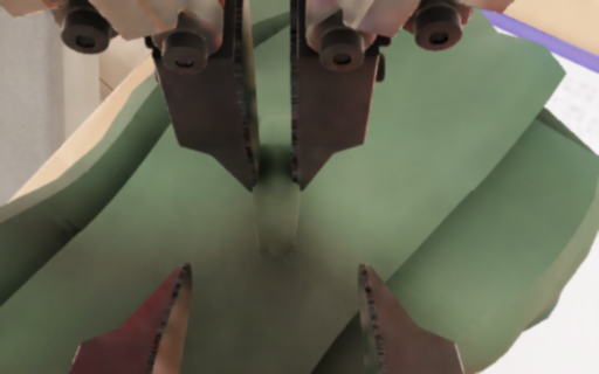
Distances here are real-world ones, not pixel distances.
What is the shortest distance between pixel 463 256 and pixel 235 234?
73mm

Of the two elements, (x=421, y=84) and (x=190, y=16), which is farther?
(x=421, y=84)

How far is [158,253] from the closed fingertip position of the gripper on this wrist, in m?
0.04

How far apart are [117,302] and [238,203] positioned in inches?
1.48

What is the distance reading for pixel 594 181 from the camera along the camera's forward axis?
213mm

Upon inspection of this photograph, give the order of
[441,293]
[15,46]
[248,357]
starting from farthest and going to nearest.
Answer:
[15,46] > [441,293] > [248,357]

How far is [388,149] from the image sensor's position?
0.598 ft

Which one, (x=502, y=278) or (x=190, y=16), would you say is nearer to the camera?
(x=190, y=16)

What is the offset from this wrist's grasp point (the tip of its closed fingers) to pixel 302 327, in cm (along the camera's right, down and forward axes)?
(0.6, 1.4, 1.0)

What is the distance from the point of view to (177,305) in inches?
5.26

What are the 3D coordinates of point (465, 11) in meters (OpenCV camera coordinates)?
(0.022, -0.023, 0.094)

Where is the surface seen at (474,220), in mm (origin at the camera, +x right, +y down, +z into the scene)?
(51, 10, 208)

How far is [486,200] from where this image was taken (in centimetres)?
21.1

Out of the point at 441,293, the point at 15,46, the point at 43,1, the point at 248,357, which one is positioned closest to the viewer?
the point at 43,1

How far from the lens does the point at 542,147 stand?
0.712ft

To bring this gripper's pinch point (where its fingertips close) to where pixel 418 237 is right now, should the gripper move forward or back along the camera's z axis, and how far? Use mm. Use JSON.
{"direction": "forward", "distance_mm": 22}

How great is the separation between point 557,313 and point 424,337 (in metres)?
0.30

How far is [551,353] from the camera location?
38.6cm

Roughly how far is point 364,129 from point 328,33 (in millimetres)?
30

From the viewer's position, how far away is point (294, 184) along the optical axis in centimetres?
15.2

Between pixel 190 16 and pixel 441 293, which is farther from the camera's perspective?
pixel 441 293

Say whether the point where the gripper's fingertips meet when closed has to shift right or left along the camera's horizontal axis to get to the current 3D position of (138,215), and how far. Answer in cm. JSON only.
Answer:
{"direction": "left", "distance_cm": 3.6}

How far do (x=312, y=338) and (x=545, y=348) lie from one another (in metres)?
0.26

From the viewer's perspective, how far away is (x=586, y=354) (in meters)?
0.39

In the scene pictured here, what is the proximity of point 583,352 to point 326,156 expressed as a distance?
30.7cm

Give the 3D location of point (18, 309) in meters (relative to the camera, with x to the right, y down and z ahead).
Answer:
(-0.067, 0.029, 0.168)

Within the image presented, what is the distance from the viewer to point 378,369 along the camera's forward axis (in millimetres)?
113
